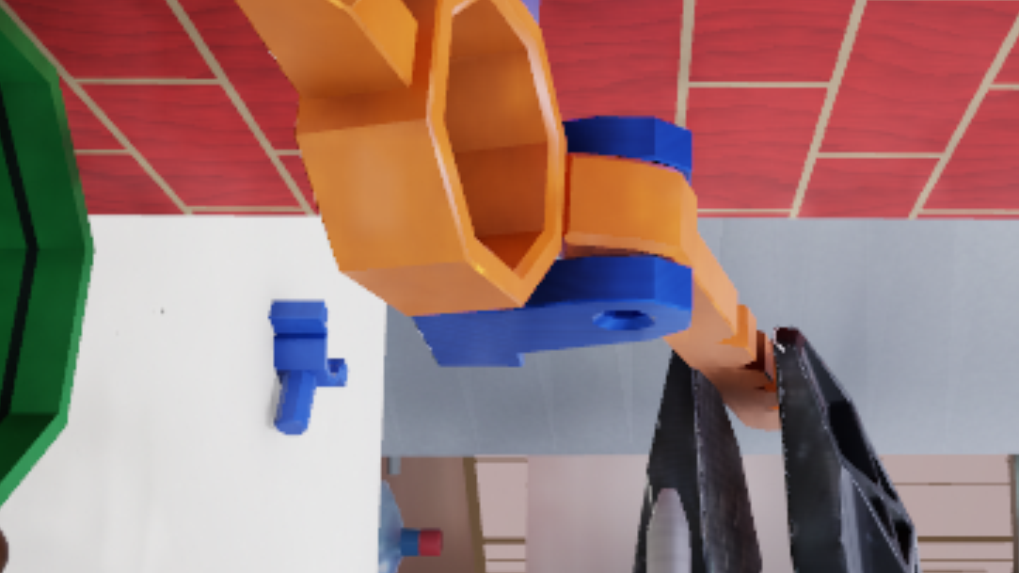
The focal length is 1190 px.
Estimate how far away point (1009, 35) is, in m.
0.17
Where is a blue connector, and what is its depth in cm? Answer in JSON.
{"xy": [300, 351], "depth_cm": 46.8}
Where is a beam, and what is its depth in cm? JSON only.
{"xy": [478, 139], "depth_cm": 12.0}
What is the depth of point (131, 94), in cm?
19.1
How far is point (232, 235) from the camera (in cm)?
42.3
